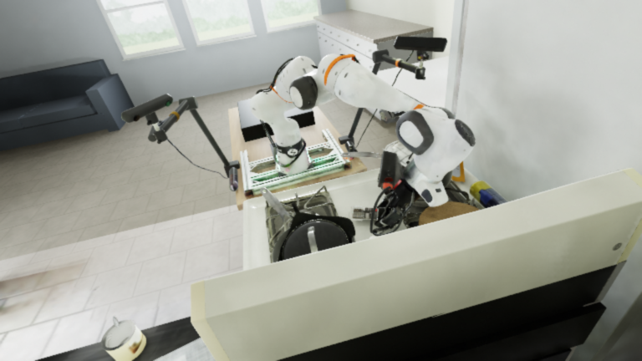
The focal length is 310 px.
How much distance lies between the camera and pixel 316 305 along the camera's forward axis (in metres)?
0.471

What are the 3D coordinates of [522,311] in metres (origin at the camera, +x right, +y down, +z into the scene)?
(0.396, 0.257, 0.613)

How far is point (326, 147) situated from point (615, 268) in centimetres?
119.3

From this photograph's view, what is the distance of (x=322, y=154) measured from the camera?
1625mm

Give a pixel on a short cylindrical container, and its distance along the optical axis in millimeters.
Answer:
[127,335], 900 millimeters

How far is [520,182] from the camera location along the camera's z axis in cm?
85.8

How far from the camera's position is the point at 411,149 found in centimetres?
74.4

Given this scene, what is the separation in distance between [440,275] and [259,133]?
1.534 meters

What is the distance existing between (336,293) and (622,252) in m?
0.539

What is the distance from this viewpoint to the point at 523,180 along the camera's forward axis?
84.4cm

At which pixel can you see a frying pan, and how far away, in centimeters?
(280, 241), 79.8 centimeters

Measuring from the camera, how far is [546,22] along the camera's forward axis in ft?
2.203

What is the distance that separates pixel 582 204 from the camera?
1.656 feet

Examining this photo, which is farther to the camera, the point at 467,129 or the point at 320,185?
the point at 320,185

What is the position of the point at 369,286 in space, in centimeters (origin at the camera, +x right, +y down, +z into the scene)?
(7.3, 16.0, 47.3)

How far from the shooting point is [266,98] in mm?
1222

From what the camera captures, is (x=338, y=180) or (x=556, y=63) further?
(x=338, y=180)

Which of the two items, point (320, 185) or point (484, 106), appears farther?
point (320, 185)

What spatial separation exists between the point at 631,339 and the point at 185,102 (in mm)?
1476
